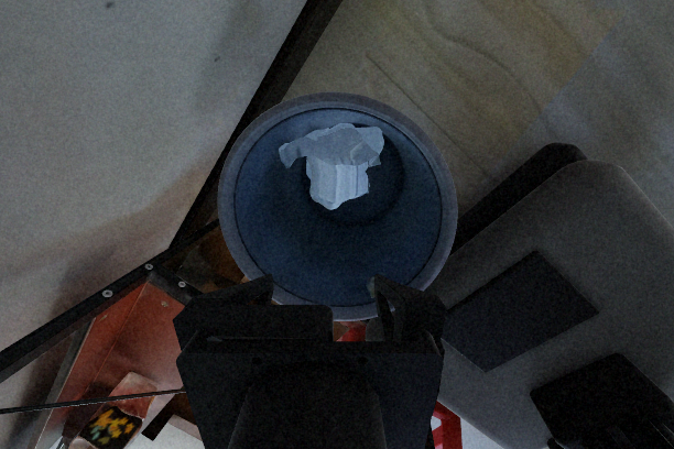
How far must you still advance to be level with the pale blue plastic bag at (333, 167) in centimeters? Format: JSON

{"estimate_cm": 30.4}

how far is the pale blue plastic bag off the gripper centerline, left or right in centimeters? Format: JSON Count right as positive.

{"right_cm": 0.3}

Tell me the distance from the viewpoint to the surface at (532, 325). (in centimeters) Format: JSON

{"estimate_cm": 40.2}

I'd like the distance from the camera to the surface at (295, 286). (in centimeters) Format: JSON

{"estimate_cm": 37.1}

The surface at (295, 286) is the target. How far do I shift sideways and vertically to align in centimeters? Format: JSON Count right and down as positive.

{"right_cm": -4.9, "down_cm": 9.8}

